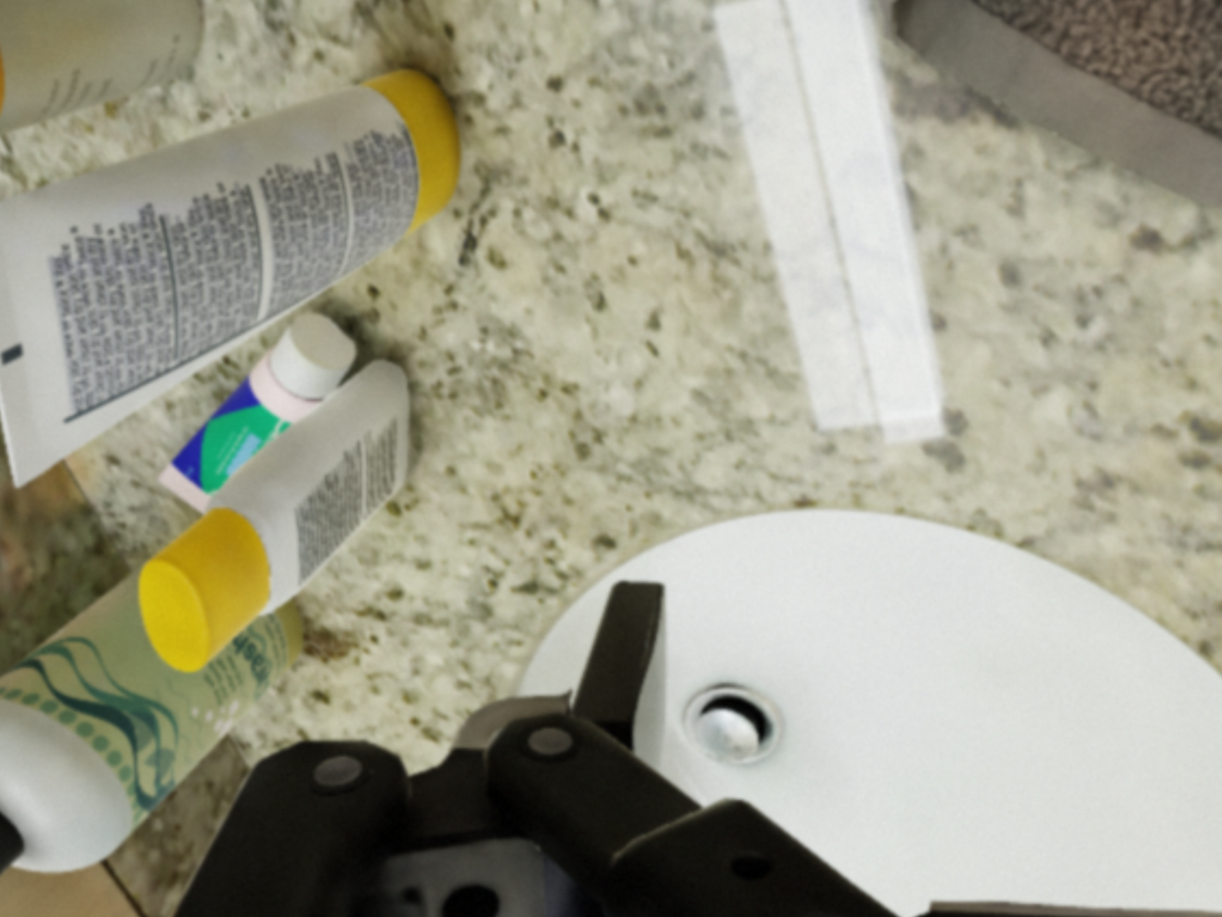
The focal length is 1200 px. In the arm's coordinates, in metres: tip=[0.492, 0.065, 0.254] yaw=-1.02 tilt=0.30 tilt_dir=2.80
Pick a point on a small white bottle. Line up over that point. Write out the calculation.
Small white bottle: at (293, 484)
Spot straight below the gripper: (1059, 222)
Gap right in the image ≈ -0.200 m
Gap up in the image ≈ -0.078 m
Image right, in the arm's axes = (cos(yaw), sin(yaw)) = (cos(-1.02), sin(-1.02)) = (0.523, -0.852)
Image up, in the arm's axes = (-sin(yaw), cos(yaw)) = (0.852, 0.523)
Move = gap right × image right + gap up × image up = -0.200 × (0.523, -0.852) + (-0.078) × (0.852, 0.523) = (-0.171, 0.130) m
New position = tip + move = (0.492, 0.065) + (-0.171, 0.130) = (0.321, 0.195) m
Length of the move = √((-0.171)² + 0.130²) = 0.215 m
Lined up before moving (within 0.02 m)? 0.215 ≥ 0.02, so no
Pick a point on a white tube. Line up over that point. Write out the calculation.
White tube: at (66, 330)
Spot straight below the gripper: (1059, 222)
Gap right in the image ≈ -0.188 m
Gap up in the image ≈ 0.000 m
Image right, in the arm's axes = (cos(yaw), sin(yaw)) = (cos(-1.02), sin(-1.02)) = (0.523, -0.852)
Image up, in the arm's axes = (-sin(yaw), cos(yaw)) = (0.852, 0.523)
Move = gap right × image right + gap up × image up = -0.188 × (0.523, -0.852) + 0.000 × (0.852, 0.523) = (-0.098, 0.160) m
New position = tip + move = (0.492, 0.065) + (-0.098, 0.160) = (0.394, 0.225) m
Length of the move = √((-0.098)² + 0.160²) = 0.188 m
Lined up before moving (within 0.02 m)? 0.188 ≥ 0.02, so no
